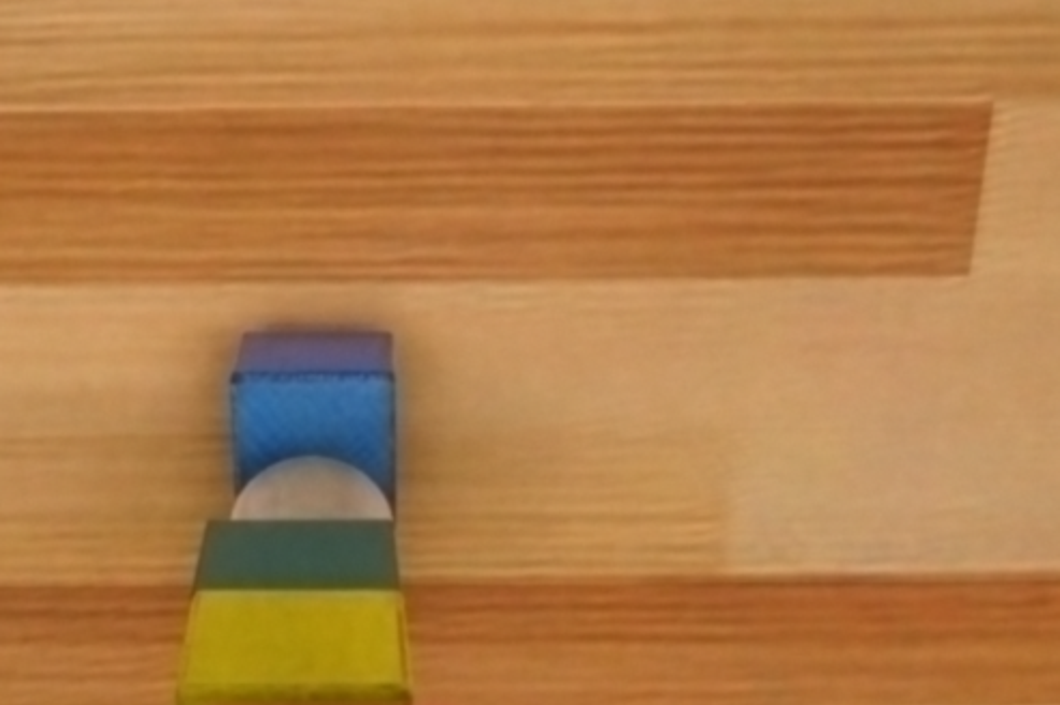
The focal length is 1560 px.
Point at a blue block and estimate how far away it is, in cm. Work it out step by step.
Location: (278, 381)
Edge pixels: (232, 429), (395, 429)
Span in the image = 395 - 232 = 163 px
True span ≈ 2.8 cm
Depth = focal length · true span / span in the image = 1560 · 2.8 / 163 = 26.8 cm
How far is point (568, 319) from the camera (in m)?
0.291
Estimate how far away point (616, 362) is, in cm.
29.4
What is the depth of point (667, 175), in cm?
28.1
